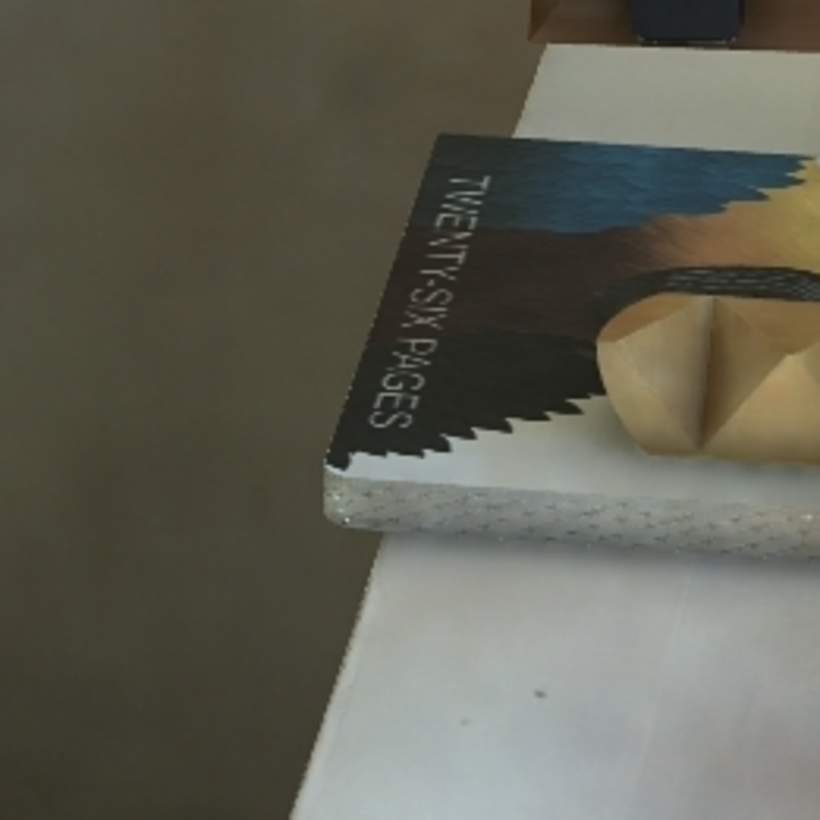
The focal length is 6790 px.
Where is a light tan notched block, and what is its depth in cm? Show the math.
Location: (815, 394)
Edge pixels: (786, 464), (796, 301)
Apparent span = sqrt((796 - 786)**2 + (464 - 301)**2) = 163 px
Actual span ~ 3.2 cm
Distance from the camera = focal length * actual span / apparent span = 6790 * 3.2 / 163 = 133.3 cm
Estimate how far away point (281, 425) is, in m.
1.825
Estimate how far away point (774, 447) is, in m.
1.288
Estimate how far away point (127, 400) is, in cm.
182.8
